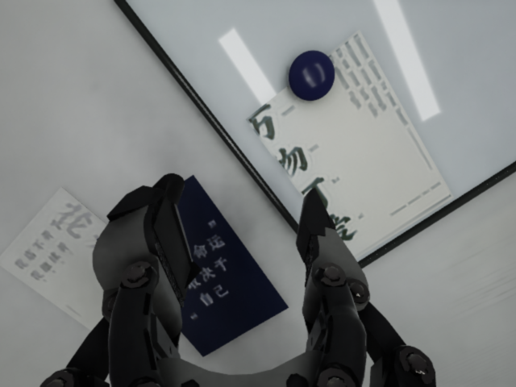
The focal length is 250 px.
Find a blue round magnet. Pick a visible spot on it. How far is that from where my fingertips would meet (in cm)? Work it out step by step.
Where the fingertips would meet: pixel (244, 201), depth ≈ 13.3 cm
Blue round magnet: pixel (302, 78), depth ≈ 15.9 cm
Ahead = object depth - fingertip depth = 15.9 - 13.3 = 2.6 cm
Right of the fingertips ≈ 3.6 cm
Down from the fingertips ≈ -7.7 cm
Distance = sqrt(ahead^2 + right^2 + down^2) = sqrt(2.6^2 + 3.6^2 + (-7.7)^2) = 8.9 cm
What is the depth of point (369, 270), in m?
0.21
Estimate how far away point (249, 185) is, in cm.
19.4
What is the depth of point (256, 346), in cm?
23.5
